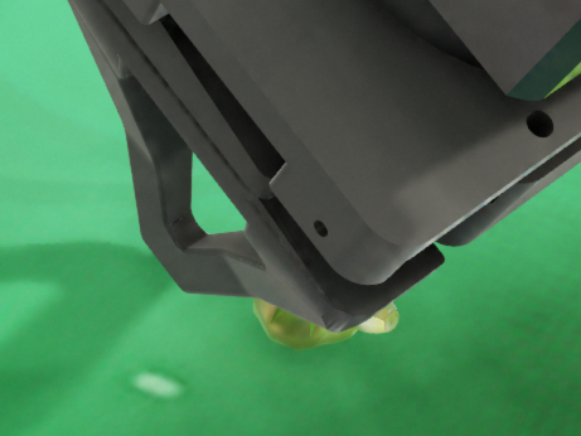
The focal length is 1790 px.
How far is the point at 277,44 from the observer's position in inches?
8.87

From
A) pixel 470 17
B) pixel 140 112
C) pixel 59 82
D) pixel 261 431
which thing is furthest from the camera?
pixel 59 82

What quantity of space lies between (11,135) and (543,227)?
0.12 metres

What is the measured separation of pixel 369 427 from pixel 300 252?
8.5 centimetres

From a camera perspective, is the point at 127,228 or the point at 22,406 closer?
the point at 22,406

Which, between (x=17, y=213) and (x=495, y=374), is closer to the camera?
(x=495, y=374)

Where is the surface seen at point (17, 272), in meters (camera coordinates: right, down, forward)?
(-0.055, 0.011, 0.357)

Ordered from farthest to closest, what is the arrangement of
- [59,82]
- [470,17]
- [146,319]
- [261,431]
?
[59,82]
[146,319]
[261,431]
[470,17]

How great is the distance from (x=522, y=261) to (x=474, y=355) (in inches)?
1.11

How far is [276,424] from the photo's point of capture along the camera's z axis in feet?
1.07

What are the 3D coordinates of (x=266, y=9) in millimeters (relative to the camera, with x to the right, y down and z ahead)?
(-3, -26, 227)

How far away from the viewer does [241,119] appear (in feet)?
0.81

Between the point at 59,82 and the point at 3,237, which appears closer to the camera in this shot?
the point at 3,237

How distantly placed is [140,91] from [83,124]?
119 millimetres

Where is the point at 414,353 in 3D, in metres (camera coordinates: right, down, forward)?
(0.023, 0.026, 0.338)

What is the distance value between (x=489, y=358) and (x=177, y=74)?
114 mm

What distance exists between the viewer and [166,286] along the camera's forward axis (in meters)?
0.35

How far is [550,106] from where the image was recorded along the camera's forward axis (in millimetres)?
237

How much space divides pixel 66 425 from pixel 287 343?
0.144 feet

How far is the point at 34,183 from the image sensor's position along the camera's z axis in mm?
378

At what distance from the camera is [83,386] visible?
1.095ft

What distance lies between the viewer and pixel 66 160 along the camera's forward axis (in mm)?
383

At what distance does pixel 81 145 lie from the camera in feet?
1.27
